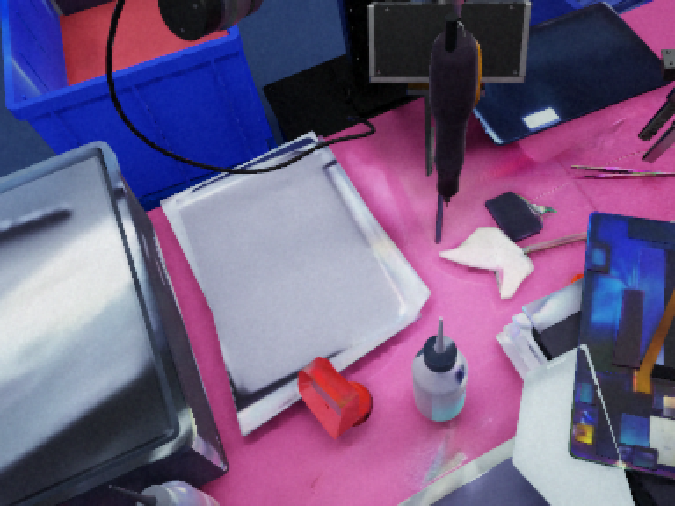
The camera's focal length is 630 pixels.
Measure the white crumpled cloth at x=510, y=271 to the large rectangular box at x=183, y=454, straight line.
377 millimeters.
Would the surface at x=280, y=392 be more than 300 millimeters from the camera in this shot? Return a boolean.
True
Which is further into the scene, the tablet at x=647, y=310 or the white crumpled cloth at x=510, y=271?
The white crumpled cloth.
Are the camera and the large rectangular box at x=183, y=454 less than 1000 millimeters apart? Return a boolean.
True
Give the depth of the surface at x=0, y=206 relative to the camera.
649 millimeters.
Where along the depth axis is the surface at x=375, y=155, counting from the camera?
792 millimeters.
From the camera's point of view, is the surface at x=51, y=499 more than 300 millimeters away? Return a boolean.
True
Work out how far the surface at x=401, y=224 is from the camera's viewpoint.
735 millimeters.
